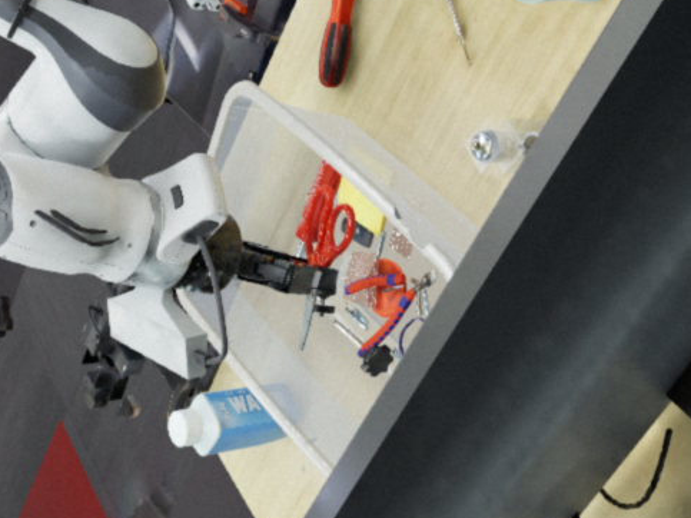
Depth reading at the side cutter near (422,284)? 1.31 m
depth of the clear plastic packet near (365,264) 1.37 m
distance camera the red scissors near (328,246) 1.21 m
how far is the side cutter near (422,284) from the clear plastic packet near (365,264) in real life 0.09 m
Checking: how far is the spot at pixel (468,211) from the spot at pixel (39,136)? 0.43 m
